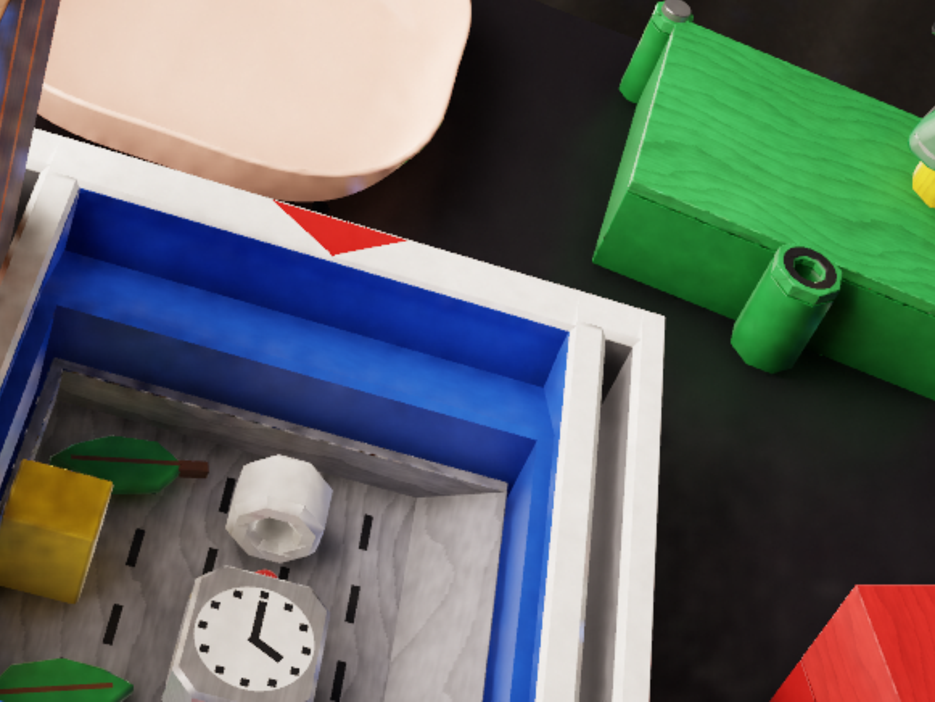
Estimate the true distance between the white ring at 288,496 and the green box at 885,269. Use metres. Return JSON.
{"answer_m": 0.201}

how wide the white ring at 288,496 is in metres? Return JSON.
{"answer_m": 0.020}

Distance from camera: which is greater, the white ring at 288,496 or the green box at 885,269? Return JSON.
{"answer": "green box"}

